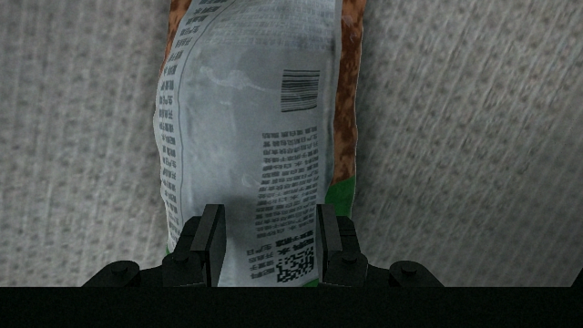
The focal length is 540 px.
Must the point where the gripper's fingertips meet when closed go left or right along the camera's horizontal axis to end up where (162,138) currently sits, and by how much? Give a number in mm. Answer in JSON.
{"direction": "left", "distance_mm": 48}

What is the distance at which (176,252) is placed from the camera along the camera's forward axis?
0.578 ft

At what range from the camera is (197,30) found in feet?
0.70

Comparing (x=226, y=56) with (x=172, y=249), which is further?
(x=172, y=249)

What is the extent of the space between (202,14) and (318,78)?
0.05 m

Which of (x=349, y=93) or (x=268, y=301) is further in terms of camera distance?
(x=349, y=93)

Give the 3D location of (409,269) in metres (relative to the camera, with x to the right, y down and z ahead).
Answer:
(0.036, 0.032, 0.165)

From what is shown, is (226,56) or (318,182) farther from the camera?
(318,182)

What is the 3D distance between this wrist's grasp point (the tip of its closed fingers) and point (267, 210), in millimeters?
17

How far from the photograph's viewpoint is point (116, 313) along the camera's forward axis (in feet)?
0.15

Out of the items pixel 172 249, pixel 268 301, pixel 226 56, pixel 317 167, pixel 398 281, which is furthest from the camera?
pixel 172 249

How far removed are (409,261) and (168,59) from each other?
0.423 ft

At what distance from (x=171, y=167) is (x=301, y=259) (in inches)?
2.79

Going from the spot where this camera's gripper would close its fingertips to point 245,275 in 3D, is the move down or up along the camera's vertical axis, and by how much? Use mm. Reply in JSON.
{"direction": "down", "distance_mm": 23}

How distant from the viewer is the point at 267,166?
22.2 cm

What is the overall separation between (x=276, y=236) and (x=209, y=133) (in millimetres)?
54

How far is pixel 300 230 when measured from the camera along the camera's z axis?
0.773 feet

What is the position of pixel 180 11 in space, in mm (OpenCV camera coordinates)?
(-46, -64, 225)

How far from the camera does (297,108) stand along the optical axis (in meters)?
0.21

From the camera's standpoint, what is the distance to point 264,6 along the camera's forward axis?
207 millimetres

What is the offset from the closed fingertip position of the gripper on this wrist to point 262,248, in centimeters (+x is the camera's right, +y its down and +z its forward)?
(-0.4, 1.0, 2.3)

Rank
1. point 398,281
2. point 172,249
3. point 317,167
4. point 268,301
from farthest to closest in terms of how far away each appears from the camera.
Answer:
1. point 172,249
2. point 317,167
3. point 398,281
4. point 268,301

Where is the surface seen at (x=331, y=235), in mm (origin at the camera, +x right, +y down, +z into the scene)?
(14, 25, 188)

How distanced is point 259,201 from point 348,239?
4.9cm

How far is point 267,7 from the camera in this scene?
0.21 m

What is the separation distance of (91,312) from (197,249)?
134mm

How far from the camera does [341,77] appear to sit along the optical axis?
217 mm
